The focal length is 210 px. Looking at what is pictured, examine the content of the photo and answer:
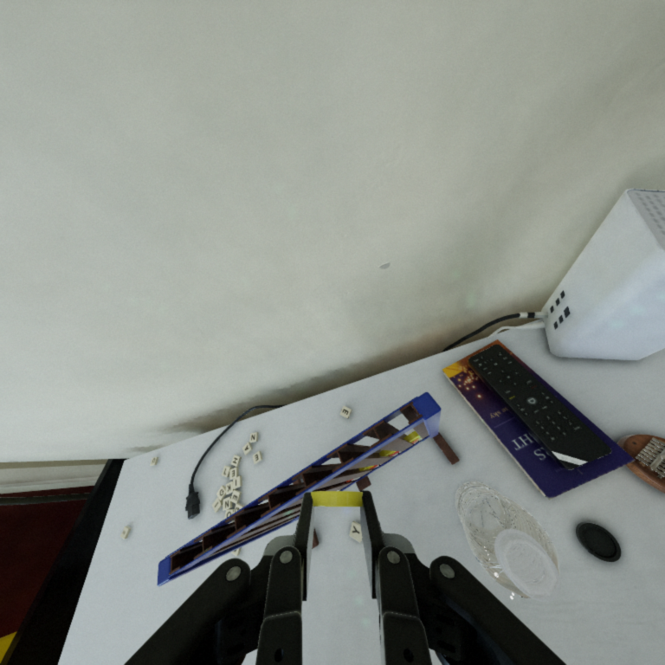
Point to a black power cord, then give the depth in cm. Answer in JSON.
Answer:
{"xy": [190, 508], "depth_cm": 44.3}

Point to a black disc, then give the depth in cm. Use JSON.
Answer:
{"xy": [600, 549], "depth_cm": 23.4}

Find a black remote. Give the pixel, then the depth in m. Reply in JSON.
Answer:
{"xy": [566, 448], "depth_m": 0.246}

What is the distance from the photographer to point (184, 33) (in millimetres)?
112

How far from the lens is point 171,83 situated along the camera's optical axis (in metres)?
0.124

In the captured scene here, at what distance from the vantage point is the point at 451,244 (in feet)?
0.839

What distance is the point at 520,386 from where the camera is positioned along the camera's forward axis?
290 millimetres

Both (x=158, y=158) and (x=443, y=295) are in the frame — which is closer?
(x=158, y=158)

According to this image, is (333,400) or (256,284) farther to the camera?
(333,400)

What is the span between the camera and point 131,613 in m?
0.409

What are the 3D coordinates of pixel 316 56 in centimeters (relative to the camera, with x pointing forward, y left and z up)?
(12.5, 1.0, 16.6)

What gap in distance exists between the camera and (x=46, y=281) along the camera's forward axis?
8.22 inches

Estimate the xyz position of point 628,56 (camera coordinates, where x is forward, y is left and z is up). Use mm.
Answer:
(148, -209, 195)

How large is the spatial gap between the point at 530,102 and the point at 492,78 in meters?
0.042

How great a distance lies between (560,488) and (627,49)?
40.4 centimetres

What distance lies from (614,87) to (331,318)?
32.5 cm

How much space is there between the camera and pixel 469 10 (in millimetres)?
121

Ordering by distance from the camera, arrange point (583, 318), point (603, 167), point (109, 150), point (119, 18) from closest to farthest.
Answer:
point (119, 18)
point (109, 150)
point (603, 167)
point (583, 318)

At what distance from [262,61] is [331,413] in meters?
0.456

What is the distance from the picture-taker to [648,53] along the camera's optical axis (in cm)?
14.8
